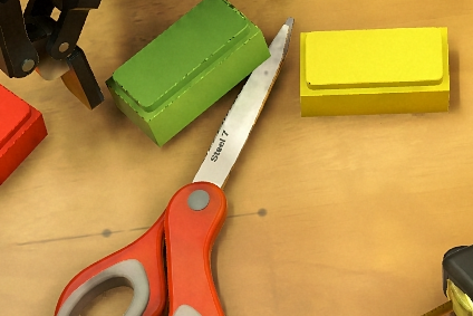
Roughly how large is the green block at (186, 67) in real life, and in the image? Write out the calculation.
True size: about 6.6 cm
Endpoints: (127, 117), (247, 18)
Size in pixels = sqrt((247 - 127)^2 + (117 - 18)^2) = 156 px
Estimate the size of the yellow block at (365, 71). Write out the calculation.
True size: about 6.3 cm
Endpoints: (300, 74), (448, 69)
Size in pixels = sqrt((448 - 300)^2 + (74 - 69)^2) = 148 px
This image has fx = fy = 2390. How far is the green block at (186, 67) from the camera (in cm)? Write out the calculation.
Distance from the camera = focal length * true size / size in pixels = 2390 * 6.6 / 156 = 101.1 cm
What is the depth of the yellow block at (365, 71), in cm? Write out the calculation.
Distance from the camera = focal length * true size / size in pixels = 2390 * 6.3 / 148 = 101.7 cm
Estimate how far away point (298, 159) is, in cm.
101.9
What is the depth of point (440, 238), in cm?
99.7
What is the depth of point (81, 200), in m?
1.013
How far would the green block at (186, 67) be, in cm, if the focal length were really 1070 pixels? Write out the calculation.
Distance from the camera = focal length * true size / size in pixels = 1070 * 6.6 / 156 = 45.3 cm
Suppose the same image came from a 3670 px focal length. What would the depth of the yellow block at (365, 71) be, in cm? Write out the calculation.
Distance from the camera = focal length * true size / size in pixels = 3670 * 6.3 / 148 = 156.2 cm
